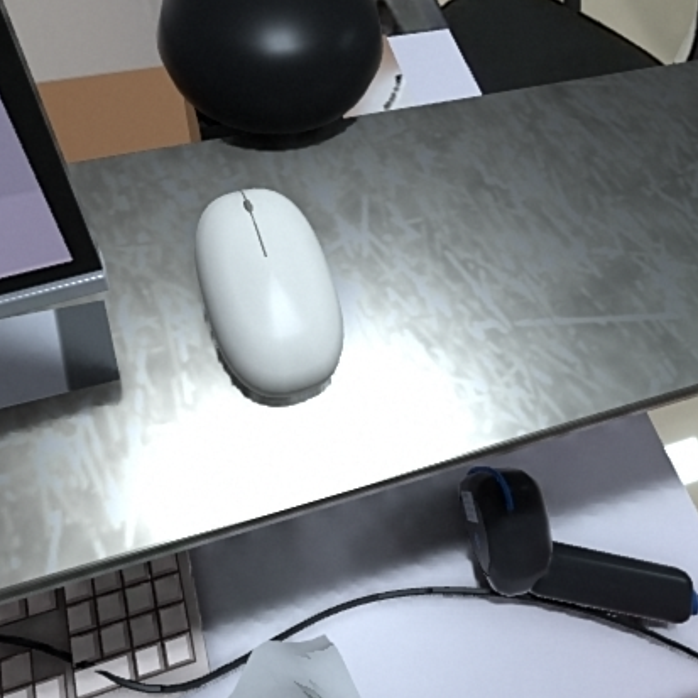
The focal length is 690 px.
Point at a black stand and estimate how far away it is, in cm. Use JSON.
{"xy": [256, 46], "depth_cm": 33.5}
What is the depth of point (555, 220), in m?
0.370
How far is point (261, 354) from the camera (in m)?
0.286
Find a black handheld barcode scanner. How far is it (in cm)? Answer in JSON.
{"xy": [514, 524], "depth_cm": 46.0}
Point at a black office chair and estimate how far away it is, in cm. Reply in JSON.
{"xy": [506, 41], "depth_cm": 126.1}
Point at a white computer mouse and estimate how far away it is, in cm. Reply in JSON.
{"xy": [247, 274], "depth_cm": 29.8}
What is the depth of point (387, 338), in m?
0.327
